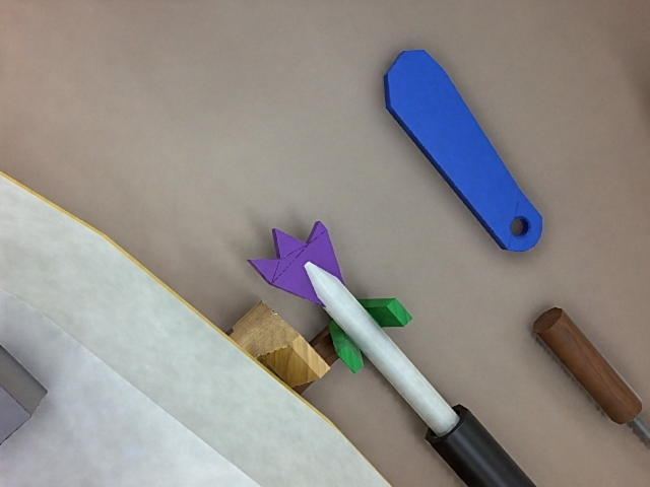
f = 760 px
Query: Please determine whether the spot at pixel [7, 224] is closer to the camera than the skeg at [448, 133]. Reply YES or NO.
Result: YES
Query: What's the distance to the spot at pixel [396, 432] from the camera position? Answer in mm.
Result: Looks like 368 millimetres.
Query: Estimate the distance from the camera to the spot at pixel [129, 462]. Answer in mm.
Result: Close to 201 millimetres.
Query: I need to know: is the spot at pixel [192, 474] over 450 millimetres from the camera? Reply YES or NO.
Result: NO
Query: At what distance from the camera does the spot at pixel [208, 184] appear? Answer in mm.
Result: It's roughly 342 millimetres from the lens.
Query: Depth estimate for the spot at pixel [437, 236], please. Answer in mm.
Result: It's 367 millimetres away.
Query: Depth to the spot at pixel [123, 258], please. Answer in mm.
Result: The depth is 236 millimetres.
Query: distance from the spot at pixel [208, 184] to the skeg at [448, 133]? Answer in mm.
Result: That's roughly 114 millimetres.
